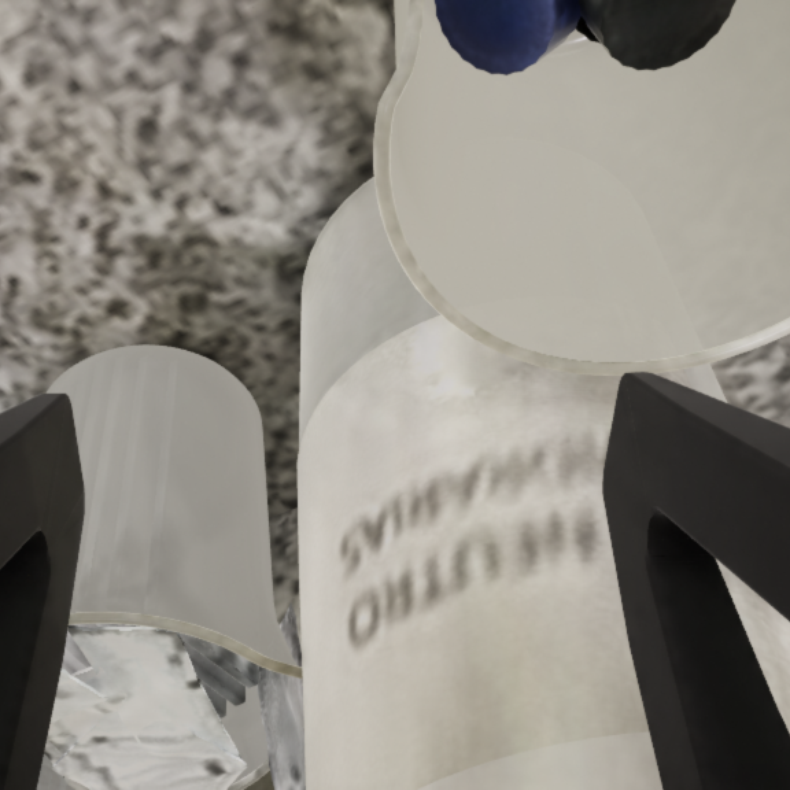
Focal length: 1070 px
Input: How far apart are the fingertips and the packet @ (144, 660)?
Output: 12.3 centimeters from the fingertips.
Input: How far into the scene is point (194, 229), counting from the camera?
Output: Approximately 25.2 centimeters.
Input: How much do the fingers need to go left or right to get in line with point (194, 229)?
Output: Around 3.2 centimeters left.
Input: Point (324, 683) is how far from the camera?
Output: The camera is 16.2 centimeters from point (324, 683).
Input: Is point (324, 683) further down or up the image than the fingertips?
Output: Point (324, 683) is further down in the image.
